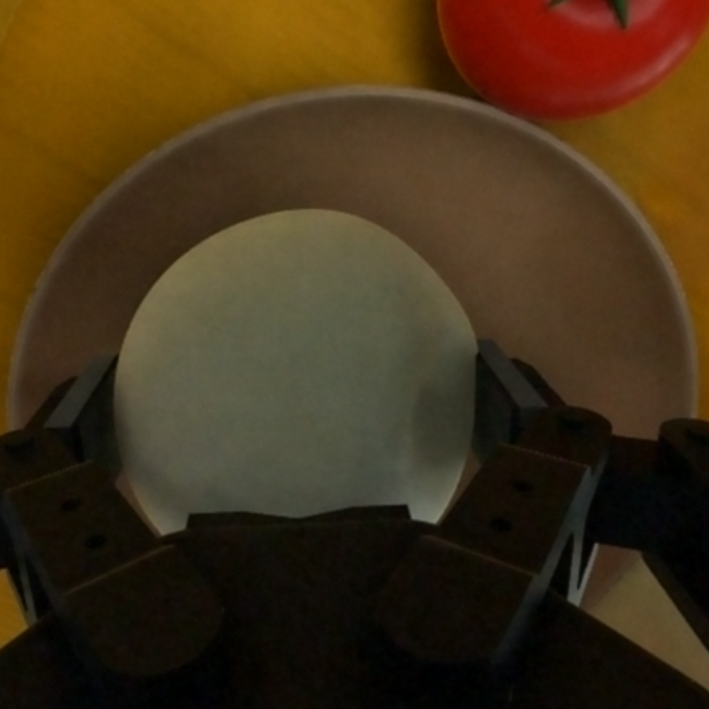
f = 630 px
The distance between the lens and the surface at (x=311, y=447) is 10.6 cm.
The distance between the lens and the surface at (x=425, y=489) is 12.5 cm.
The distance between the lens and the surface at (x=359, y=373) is 10.8 cm.
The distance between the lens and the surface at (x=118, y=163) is 17.4 cm.
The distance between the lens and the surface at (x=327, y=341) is 10.8 cm.
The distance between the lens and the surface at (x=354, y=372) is 10.8 cm.
